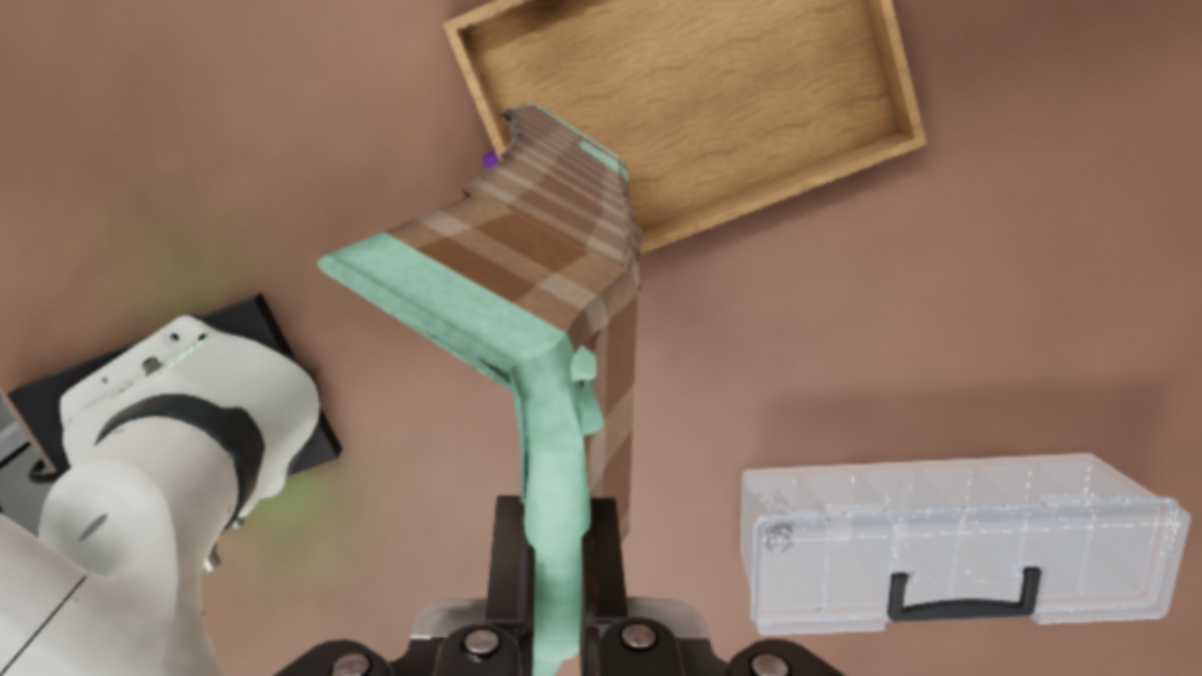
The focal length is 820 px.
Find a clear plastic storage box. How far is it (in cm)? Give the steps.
Pixel: (1085, 509)
Edges: (740, 552), (1186, 533)
Apparent span = √((1186 − 740)² + (552 − 533)²) = 446 px
Real span ≈ 37.1 cm
Distance from the camera = focal length × real span ÷ apparent span = 820 × 37.1 ÷ 446 = 68.2 cm
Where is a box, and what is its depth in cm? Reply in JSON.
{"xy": [731, 111], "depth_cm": 69.0}
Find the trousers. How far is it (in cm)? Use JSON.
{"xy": [532, 233], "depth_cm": 23.3}
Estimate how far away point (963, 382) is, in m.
0.78
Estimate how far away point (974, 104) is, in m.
0.69
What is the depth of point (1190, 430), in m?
0.79
